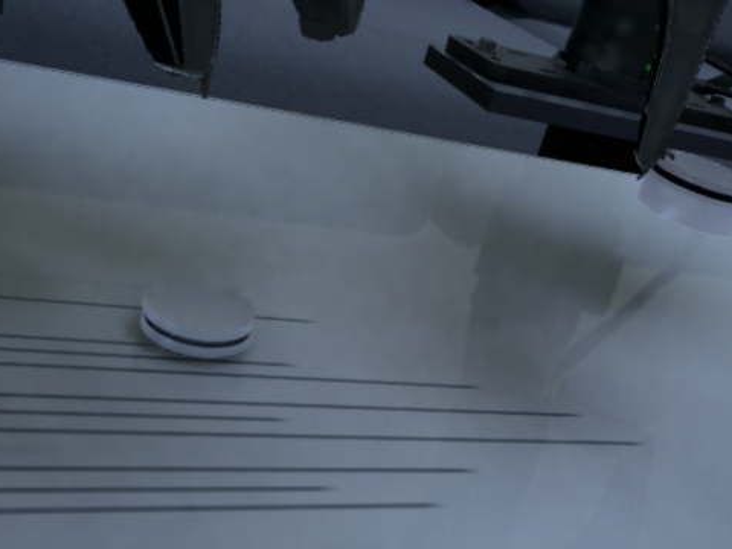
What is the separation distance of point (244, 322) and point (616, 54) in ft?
1.383

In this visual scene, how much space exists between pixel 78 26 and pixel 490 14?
24.82 inches

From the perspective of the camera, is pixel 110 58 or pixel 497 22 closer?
pixel 110 58

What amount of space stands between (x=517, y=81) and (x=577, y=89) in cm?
3.9

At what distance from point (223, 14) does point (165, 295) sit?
2.077 feet

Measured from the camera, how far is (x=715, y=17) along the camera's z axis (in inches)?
7.86

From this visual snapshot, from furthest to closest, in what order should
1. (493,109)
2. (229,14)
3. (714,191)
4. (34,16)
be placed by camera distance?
(229,14) → (34,16) → (493,109) → (714,191)

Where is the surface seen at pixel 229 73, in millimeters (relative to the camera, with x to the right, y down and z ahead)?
(-112, -165, 764)

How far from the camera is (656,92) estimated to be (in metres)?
0.215

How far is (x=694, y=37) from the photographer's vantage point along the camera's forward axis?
0.204 meters

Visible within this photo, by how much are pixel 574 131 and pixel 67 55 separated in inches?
15.65

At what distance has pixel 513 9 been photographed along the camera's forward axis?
1351 mm

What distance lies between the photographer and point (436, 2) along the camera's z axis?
1.149 metres

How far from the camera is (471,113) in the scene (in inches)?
33.50

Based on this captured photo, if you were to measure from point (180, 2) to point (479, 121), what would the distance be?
0.743 m

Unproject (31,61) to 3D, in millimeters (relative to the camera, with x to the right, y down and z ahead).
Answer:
(-254, -161, 713)

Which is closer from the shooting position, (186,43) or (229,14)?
(186,43)

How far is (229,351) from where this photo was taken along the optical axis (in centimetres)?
16.3

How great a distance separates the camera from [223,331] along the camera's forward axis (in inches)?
6.31

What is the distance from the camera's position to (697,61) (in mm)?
207

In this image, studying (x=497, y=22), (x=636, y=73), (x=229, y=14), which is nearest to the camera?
(x=636, y=73)

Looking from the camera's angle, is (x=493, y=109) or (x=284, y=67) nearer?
(x=493, y=109)

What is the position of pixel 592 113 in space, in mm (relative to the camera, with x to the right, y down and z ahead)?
(125, -89, 506)
